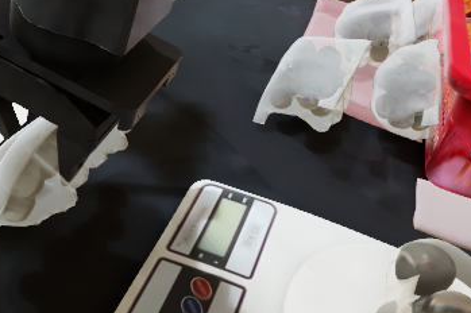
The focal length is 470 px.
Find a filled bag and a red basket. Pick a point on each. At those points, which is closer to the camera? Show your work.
Filled bag: pixel (393, 96), depth ≈ 43.5 cm
Red basket: pixel (455, 161), depth ≈ 38.9 cm
Comparison: 38.9 < 43.5
Closer to the camera: red basket
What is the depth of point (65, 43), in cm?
20.4
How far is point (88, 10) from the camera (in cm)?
18.5
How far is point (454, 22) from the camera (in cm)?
40.9
